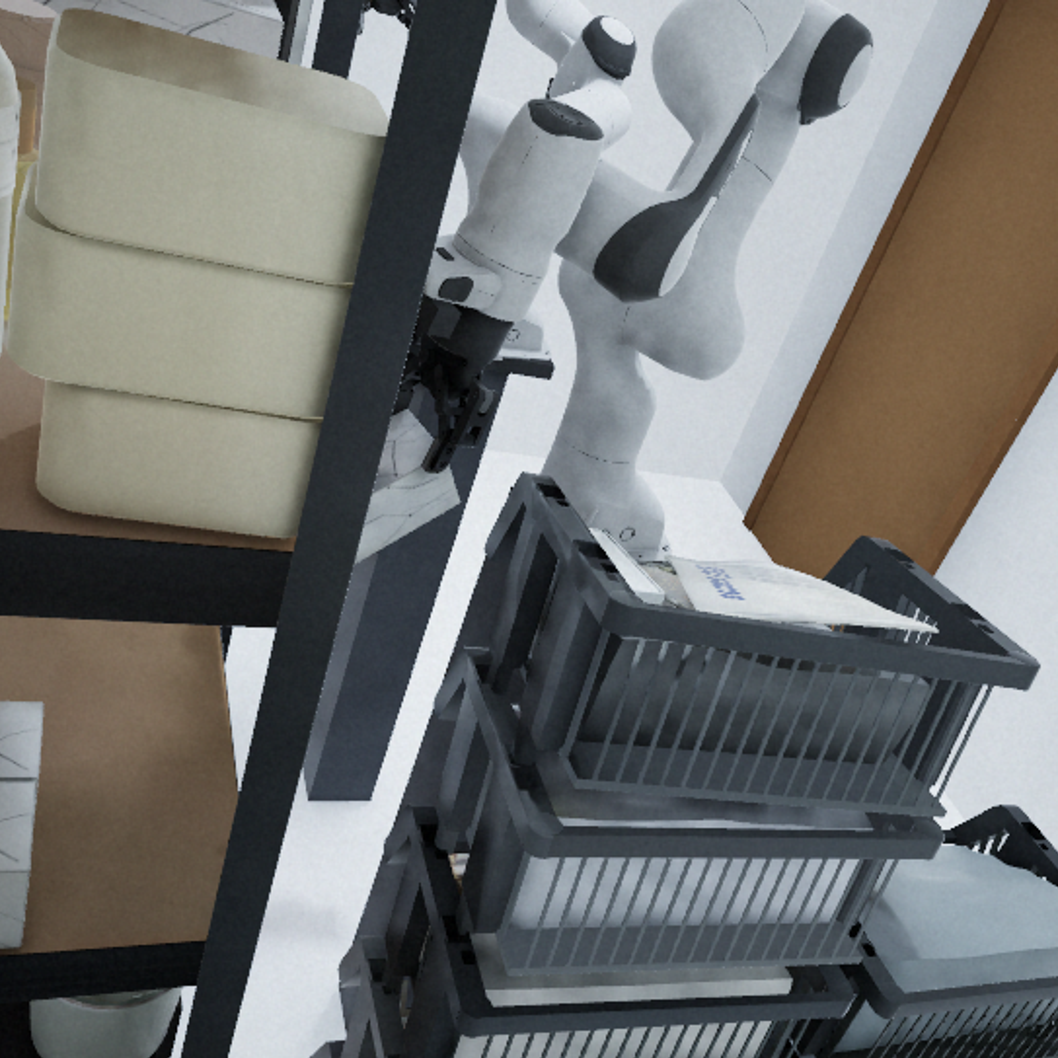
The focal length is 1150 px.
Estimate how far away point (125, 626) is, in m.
1.047
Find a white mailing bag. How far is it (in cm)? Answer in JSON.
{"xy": [766, 585], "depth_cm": 109.3}
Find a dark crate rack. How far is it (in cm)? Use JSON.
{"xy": [540, 529], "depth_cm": 101.0}
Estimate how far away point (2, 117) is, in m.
0.612
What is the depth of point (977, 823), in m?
1.590
